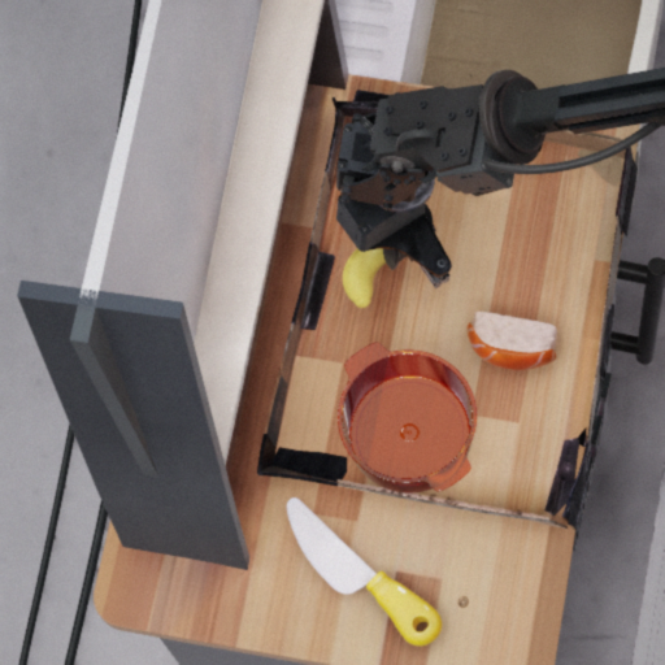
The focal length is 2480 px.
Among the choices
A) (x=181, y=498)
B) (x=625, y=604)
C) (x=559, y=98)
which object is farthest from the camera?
(x=625, y=604)

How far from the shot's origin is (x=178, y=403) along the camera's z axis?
4.216 ft

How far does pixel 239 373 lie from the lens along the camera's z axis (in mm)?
1444

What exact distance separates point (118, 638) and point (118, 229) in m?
0.928

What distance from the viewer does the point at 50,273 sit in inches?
86.24

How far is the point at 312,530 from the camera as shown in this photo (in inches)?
60.88

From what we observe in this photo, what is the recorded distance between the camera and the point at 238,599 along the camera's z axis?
5.053ft

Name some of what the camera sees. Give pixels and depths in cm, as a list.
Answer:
- yellow toy banana (360, 285): 151.7 cm
- toy knife (338, 568): 153.6 cm
- translucent pot (433, 414): 156.7 cm

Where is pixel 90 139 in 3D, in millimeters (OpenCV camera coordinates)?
(-218, -174, 2229)

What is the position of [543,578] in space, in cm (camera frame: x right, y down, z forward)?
(13.0, 15.2, 153.0)

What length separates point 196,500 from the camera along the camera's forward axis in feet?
4.700

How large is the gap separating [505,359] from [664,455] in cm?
57.6

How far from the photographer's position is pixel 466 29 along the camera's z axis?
176.5 centimetres

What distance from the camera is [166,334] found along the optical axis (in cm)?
119.8

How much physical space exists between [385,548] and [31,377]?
690 millimetres

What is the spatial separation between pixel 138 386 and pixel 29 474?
0.880m

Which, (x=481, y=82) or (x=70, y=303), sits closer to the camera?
(x=70, y=303)

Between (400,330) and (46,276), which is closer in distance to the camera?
(400,330)
